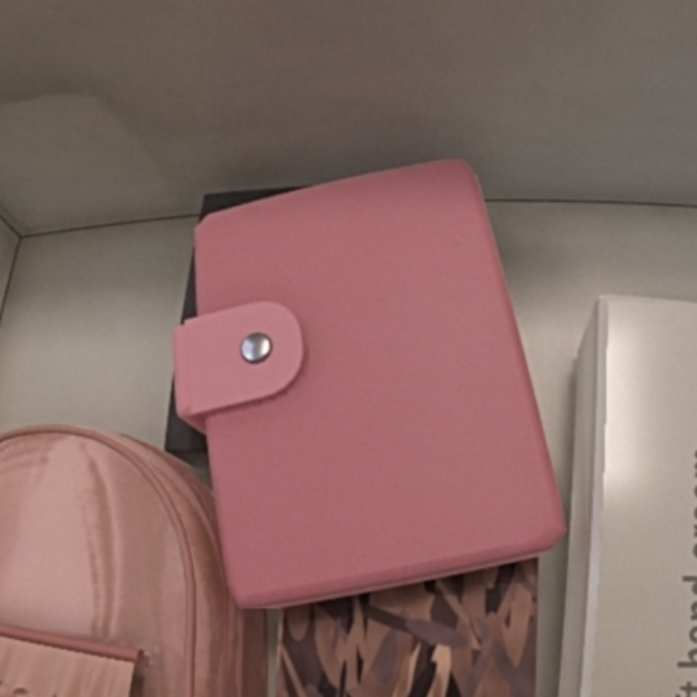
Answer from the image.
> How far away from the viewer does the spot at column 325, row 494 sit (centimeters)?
13.1cm
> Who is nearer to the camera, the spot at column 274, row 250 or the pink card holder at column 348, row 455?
The pink card holder at column 348, row 455
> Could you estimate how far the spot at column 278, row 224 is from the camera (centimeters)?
15.5cm
